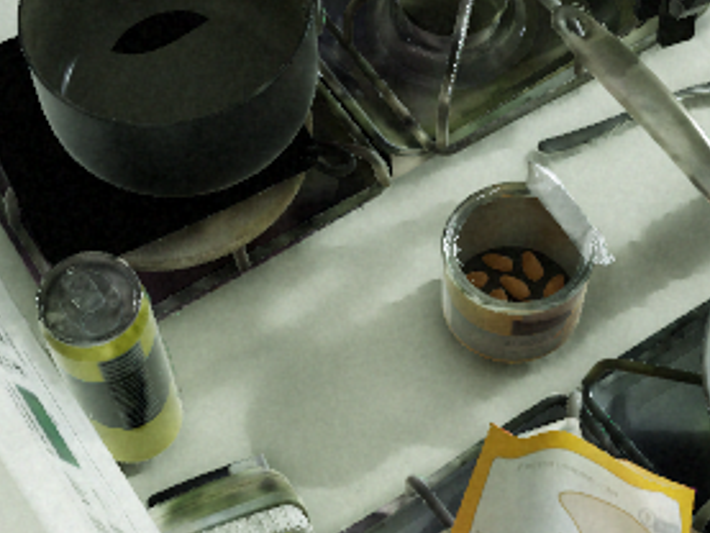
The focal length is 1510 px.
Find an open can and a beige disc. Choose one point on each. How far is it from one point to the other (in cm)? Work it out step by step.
Open can: pixel (488, 329), depth ≈ 84.4 cm
Beige disc: pixel (262, 213), depth ≈ 87.6 cm
Offset across the image ≈ 14.4 cm
Depth offset = 87.6 − 84.4 = 3.2 cm
Straight-line distance = √(offset across the image² + depth offset²) = √(14.4² + 3.2²) = 14.8 cm
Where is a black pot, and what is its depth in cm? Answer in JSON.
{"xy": [188, 134], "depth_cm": 80.7}
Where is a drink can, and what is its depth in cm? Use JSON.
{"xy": [98, 295], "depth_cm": 74.6}
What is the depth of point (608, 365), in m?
0.834
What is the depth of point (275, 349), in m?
0.893
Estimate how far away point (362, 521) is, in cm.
83.4
